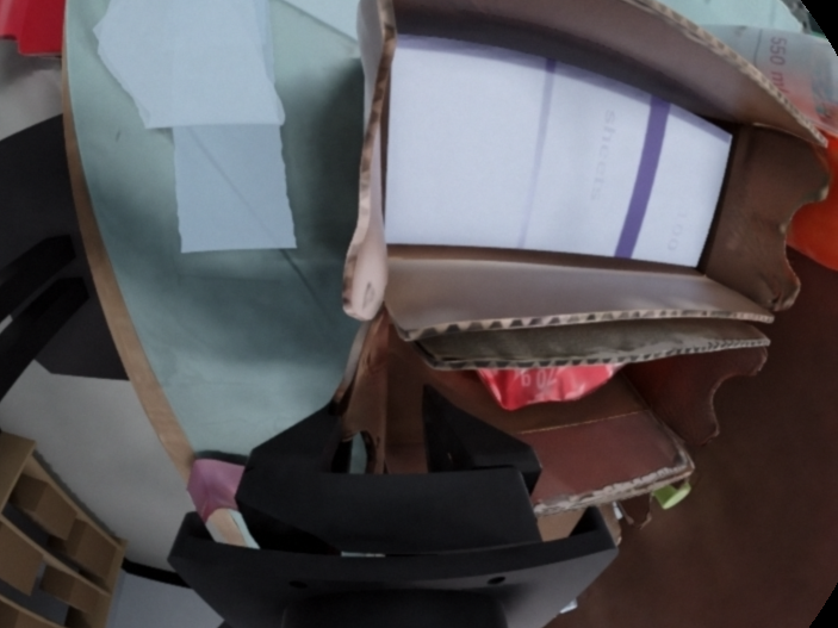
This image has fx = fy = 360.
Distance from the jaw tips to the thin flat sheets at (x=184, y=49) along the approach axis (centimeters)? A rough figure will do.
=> About 9 centimeters, forward only.
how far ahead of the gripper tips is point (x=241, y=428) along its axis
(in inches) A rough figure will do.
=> Point (x=241, y=428): 7 inches.
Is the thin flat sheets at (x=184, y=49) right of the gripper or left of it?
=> Easy: left.
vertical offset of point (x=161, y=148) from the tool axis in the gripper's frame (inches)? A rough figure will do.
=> The TCP, moving up or down in the gripper's own frame to center on point (x=161, y=148), needs to go 5 inches up.
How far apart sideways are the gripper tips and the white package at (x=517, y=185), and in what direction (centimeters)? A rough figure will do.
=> 5 centimeters right to line up with the white package at (x=517, y=185).
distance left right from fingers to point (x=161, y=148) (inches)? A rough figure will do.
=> Roughly 7 inches left for point (x=161, y=148).
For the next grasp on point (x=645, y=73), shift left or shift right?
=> My answer: right.
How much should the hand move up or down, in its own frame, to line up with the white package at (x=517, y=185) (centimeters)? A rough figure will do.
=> The gripper's vertical error to the white package at (x=517, y=185), expressed in its own frame, is 9 centimeters up.
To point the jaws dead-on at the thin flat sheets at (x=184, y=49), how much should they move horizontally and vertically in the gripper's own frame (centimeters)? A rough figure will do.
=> The in-plane displacement from the gripper axis to the thin flat sheets at (x=184, y=49) amounts to 13 centimeters left and 18 centimeters up.
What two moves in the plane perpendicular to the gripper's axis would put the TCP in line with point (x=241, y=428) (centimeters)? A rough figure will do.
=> The in-plane displacement from the gripper axis to point (x=241, y=428) amounts to 17 centimeters left and 19 centimeters down.
